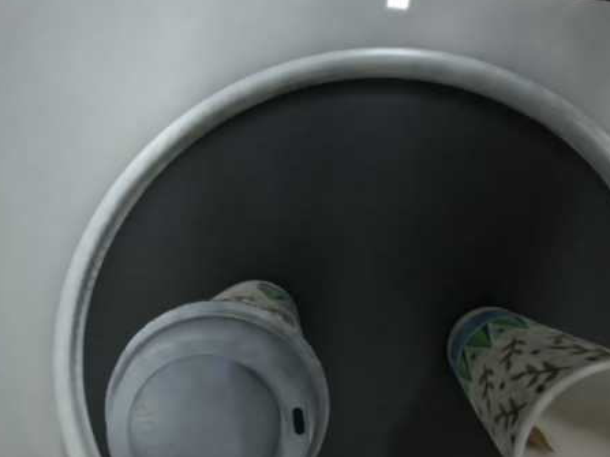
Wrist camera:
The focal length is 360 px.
The white lid located at x=235, y=426 sits five inches from the camera.
Of the surface at x=29, y=225 and the surface at x=183, y=386, nearest the camera position is the surface at x=183, y=386.
Relative to the camera, the surface at x=292, y=389 sits at a depth of five inches.
The white lid located at x=235, y=426 and the surface at x=183, y=386 are one inch apart.
